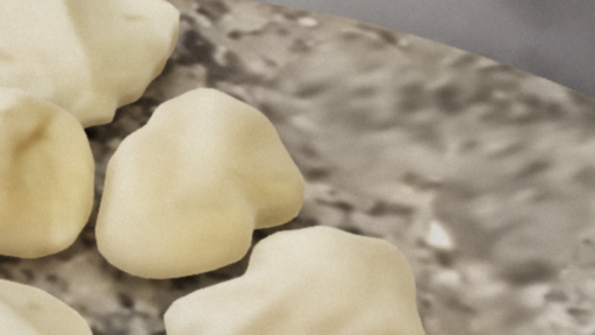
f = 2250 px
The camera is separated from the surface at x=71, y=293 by 0.56 m.
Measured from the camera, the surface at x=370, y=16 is 0.69 m away.
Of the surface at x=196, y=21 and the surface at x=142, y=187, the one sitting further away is the surface at x=196, y=21.
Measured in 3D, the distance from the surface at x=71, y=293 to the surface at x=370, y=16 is 0.17 m.
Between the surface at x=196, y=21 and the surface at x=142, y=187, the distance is 0.11 m.
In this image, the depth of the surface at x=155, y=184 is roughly 0.55 m.
